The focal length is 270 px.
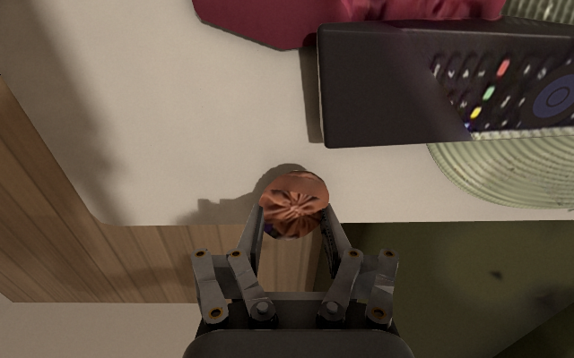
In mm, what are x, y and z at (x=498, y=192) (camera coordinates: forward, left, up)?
(254, -195, -13)

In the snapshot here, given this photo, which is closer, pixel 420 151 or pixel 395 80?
pixel 395 80

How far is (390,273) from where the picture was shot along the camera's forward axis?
0.444 feet

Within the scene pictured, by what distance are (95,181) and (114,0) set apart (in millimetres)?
152

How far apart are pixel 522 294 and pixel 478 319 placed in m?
0.203

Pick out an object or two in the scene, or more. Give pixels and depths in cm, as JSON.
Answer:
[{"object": "brown gathered fabric flower", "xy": [298, 194], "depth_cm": 20.5}, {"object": "black remote control", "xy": [394, 87], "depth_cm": 15.7}]

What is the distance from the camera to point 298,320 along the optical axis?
0.377 feet

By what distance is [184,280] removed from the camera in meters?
1.759

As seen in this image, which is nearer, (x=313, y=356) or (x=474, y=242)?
(x=313, y=356)

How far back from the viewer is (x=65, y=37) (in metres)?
0.166

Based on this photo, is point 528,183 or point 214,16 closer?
point 214,16

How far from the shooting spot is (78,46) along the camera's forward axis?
0.170 m

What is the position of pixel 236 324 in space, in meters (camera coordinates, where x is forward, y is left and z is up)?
(0.113, 0.021, -0.060)

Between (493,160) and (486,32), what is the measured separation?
125mm

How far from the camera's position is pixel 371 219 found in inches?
10.95

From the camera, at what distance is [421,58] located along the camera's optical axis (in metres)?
0.148

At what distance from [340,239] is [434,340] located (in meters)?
1.299

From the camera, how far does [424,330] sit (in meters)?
1.075
